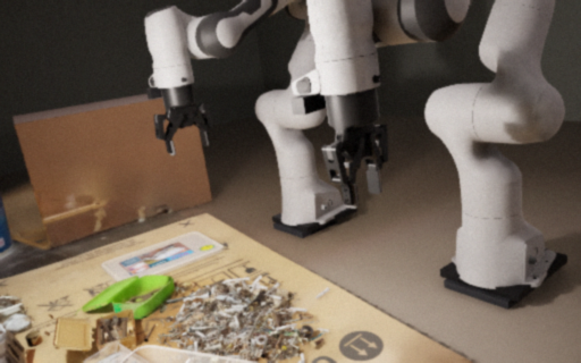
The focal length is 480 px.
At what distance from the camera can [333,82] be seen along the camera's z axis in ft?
2.155

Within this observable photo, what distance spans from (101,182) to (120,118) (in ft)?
0.748

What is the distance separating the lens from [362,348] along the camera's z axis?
2.681ft

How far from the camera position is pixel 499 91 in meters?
0.840

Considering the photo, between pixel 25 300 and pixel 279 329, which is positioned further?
pixel 25 300

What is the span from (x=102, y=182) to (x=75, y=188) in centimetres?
8.9

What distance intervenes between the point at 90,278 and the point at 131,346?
1.377 ft

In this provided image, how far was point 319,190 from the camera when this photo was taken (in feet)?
4.632

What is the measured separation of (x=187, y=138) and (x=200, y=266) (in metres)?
0.657

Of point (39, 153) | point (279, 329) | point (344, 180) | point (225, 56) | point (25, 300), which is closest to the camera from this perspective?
point (344, 180)

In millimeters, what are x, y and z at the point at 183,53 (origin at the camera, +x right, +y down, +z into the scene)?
(-250, -297, 1117)

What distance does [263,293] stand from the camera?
1011 millimetres

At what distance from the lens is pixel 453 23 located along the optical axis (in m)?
0.621

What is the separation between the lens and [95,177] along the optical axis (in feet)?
5.365

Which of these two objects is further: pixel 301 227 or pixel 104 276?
pixel 301 227

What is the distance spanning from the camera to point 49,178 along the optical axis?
1563mm

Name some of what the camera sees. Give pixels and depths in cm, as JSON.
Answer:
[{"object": "green case", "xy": [135, 285], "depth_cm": 112.8}]

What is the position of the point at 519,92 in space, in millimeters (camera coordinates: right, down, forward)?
(389, -151, 816)
